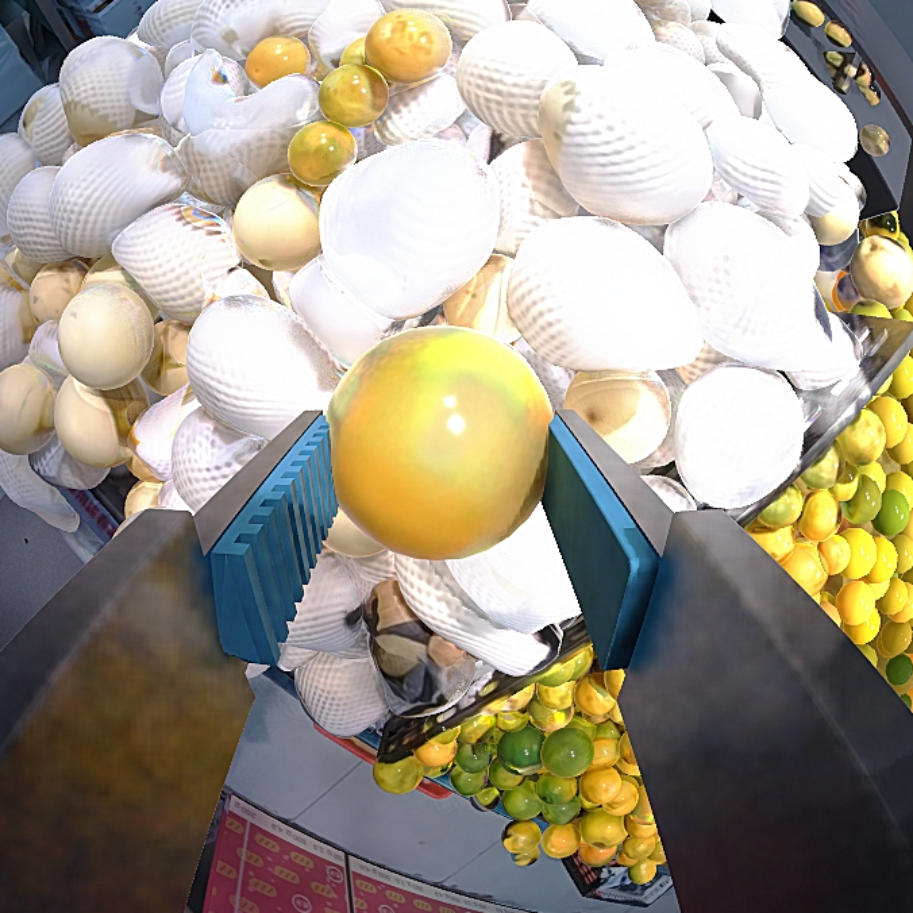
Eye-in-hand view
gripper advance to level with the green mandarin located at (558, 747) ... 17.3 cm
the wrapped fruit located at (638, 147) offset from the fingertips along pointing direction ... 15.3 cm
the wrapped fruit located at (638, 147) left or right of hand ... right
gripper line to the green mandarin located at (558, 747), vertical (wrist cam) ... down 38.8 cm
sideways alignment to the green mandarin located at (558, 747) ... right 11.2 cm
